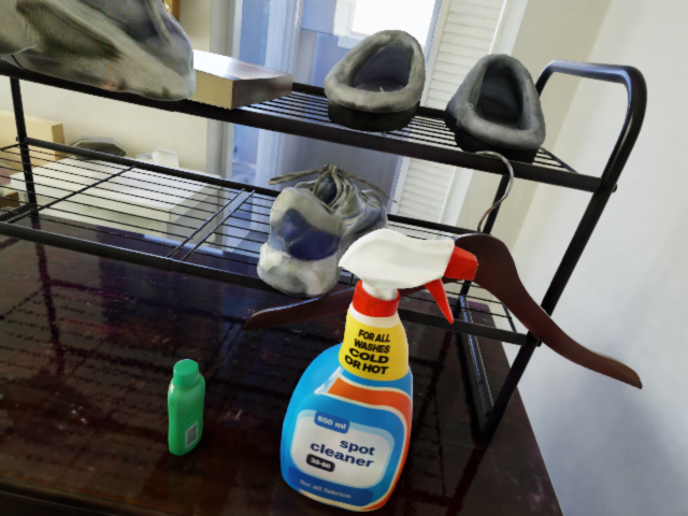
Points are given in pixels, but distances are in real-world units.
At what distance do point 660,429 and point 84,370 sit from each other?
807 millimetres

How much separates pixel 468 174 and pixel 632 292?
0.757 meters

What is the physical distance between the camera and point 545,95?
1.279 m

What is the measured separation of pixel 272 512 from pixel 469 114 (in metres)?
0.406

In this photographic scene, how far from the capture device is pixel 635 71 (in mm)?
370

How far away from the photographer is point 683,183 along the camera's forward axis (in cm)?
73.5

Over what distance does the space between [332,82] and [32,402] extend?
444 millimetres

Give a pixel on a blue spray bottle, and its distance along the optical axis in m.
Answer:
(328, 452), 0.374 m

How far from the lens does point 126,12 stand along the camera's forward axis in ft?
0.732

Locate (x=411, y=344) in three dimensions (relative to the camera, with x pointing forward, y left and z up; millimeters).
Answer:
(656, -101, -130)

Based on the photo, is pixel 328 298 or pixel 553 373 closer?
pixel 328 298

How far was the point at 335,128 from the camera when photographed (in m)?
0.390

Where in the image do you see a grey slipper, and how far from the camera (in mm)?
[369, 75], 582 mm

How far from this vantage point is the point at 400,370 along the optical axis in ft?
1.159

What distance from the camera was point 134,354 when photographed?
540mm

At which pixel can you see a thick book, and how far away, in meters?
[231, 80], 0.369 meters

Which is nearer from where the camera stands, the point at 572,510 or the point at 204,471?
the point at 204,471

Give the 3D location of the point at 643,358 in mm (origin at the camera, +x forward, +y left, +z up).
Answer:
(736, -505, -169)

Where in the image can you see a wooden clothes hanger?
(488, 274)

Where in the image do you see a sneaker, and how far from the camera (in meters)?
[305,256], 0.435 meters

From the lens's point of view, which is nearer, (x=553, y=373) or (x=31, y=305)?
(x=31, y=305)

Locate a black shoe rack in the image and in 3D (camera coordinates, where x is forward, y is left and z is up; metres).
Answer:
[320,132], at (0.390, 0.021, 0.112)

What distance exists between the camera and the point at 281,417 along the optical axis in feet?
1.617
